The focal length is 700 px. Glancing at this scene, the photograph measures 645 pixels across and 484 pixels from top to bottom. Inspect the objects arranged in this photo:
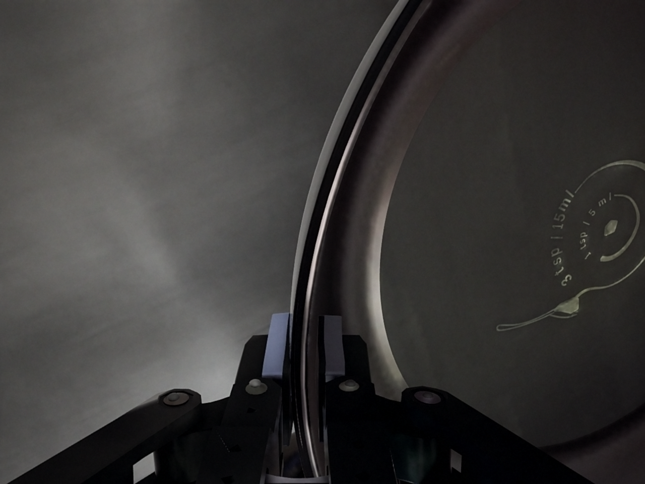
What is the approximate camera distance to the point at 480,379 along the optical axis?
0.933 feet

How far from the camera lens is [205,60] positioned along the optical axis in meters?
0.245

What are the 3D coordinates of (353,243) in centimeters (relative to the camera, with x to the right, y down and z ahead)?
(1.1, 0.1, 23.9)

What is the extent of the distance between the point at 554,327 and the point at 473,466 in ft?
0.524

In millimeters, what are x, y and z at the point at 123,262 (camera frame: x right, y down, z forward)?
(-72, 7, 254)

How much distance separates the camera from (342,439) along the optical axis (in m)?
0.141

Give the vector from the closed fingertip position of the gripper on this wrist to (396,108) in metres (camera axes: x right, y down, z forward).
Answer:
(0.029, -0.073, 0.015)

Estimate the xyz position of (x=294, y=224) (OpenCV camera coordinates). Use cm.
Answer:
(-1.1, -0.7, 27.7)

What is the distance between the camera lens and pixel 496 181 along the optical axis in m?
0.254

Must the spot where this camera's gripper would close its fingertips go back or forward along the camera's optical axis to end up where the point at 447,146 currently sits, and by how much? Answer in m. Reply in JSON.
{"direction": "forward", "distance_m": 0.028}

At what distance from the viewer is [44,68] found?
0.225 meters

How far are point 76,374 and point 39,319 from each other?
2.6cm

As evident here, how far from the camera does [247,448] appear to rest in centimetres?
13.9

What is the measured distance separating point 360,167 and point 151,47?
8.1cm

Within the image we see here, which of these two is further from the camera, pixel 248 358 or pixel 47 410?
pixel 47 410

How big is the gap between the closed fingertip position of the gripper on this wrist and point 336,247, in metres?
0.036

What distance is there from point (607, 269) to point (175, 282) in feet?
0.578

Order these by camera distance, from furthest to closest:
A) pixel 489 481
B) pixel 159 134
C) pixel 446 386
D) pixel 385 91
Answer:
pixel 446 386 → pixel 159 134 → pixel 385 91 → pixel 489 481

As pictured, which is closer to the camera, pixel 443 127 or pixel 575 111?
pixel 443 127

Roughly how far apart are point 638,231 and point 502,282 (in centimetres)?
6.8

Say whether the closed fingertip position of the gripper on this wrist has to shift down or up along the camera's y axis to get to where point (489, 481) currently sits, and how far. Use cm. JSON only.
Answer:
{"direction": "down", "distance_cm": 1.9}

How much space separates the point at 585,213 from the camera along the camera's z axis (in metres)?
0.277

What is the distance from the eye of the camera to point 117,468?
0.143 meters

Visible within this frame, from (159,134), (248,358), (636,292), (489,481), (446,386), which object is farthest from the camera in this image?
(636,292)

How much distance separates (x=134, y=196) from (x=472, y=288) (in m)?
0.129

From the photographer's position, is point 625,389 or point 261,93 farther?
point 625,389

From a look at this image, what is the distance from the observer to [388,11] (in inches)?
10.53
